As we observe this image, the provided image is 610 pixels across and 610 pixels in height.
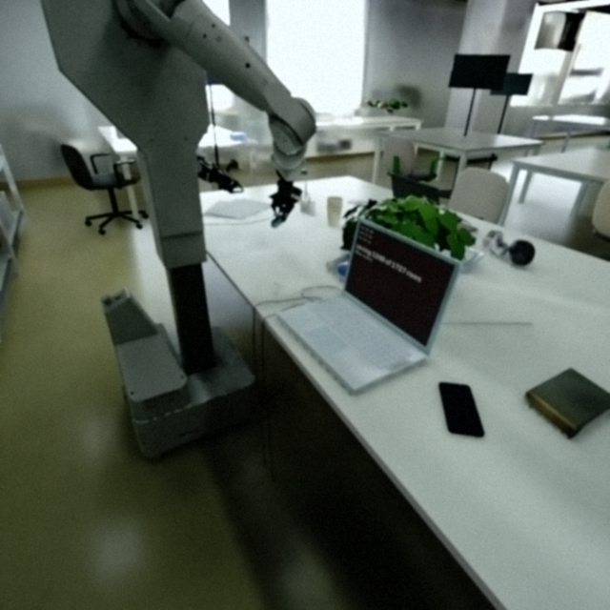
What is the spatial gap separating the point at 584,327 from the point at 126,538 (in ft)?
5.271

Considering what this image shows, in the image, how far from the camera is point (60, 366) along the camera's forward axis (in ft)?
6.735

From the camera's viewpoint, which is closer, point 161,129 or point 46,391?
point 161,129

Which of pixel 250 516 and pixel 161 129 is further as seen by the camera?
pixel 250 516

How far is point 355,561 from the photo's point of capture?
1252 mm

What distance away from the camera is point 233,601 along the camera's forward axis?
1.151m

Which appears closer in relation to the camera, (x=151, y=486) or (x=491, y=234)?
(x=151, y=486)

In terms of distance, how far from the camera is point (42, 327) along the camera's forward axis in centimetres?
236.1

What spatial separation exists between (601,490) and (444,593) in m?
0.759

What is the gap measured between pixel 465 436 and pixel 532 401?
0.190 metres

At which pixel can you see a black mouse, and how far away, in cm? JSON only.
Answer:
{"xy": [518, 254], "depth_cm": 142.9}

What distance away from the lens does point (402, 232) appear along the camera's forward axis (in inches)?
45.78

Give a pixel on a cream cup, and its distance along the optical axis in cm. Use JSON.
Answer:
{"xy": [333, 220], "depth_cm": 180.1}

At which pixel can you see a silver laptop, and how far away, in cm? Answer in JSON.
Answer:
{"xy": [400, 273], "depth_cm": 100.6}

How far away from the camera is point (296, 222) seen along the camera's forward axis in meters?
1.876

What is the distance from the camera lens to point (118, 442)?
1.638 m

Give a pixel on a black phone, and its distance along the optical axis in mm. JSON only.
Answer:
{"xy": [457, 395], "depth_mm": 861}

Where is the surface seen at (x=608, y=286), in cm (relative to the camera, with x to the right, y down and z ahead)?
(106.6, -6.5, 135.0)

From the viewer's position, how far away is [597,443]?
0.763 m

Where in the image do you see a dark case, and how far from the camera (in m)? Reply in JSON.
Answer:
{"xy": [562, 395], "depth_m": 0.834}

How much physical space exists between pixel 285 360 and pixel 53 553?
123.2 centimetres

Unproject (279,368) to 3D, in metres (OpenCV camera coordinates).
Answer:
(-0.136, 0.341, 2.071)
